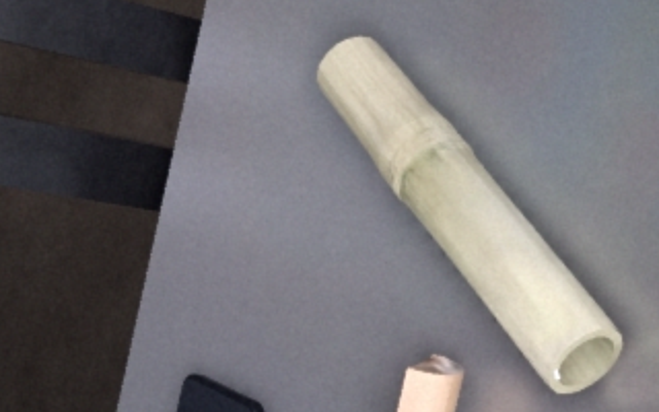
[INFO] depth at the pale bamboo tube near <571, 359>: 76.0 cm
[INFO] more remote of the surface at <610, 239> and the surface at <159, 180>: The surface at <159, 180>
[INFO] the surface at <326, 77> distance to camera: 87.7 cm
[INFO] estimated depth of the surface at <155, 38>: 112.0 cm
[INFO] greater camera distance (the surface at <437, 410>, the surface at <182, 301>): The surface at <182, 301>
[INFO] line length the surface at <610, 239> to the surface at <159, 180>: 45.6 cm
